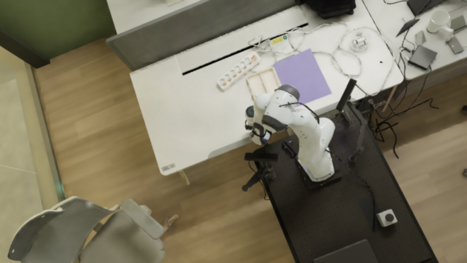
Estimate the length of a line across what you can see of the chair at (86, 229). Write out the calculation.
Physical size ≈ 78.9 cm
Opposite edges: (18, 229), (167, 229)
Apparent size = 167 − 18 = 149 px
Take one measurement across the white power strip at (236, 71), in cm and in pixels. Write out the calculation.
Physical size ≈ 34.1 cm
Opposite edges: (219, 86), (260, 52)
Apparent size = √((260 − 219)² + (86 − 52)²) = 53 px
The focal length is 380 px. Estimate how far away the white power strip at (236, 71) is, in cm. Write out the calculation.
Distance = focal length × physical size ÷ apparent size = 380 × 34.1 ÷ 53 = 244.5 cm
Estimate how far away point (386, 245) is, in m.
2.06
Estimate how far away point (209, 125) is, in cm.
240.1
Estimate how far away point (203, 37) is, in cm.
250.6
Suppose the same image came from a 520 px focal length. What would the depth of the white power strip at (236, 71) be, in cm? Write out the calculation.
Distance = focal length × physical size ÷ apparent size = 520 × 34.1 ÷ 53 = 334.6 cm
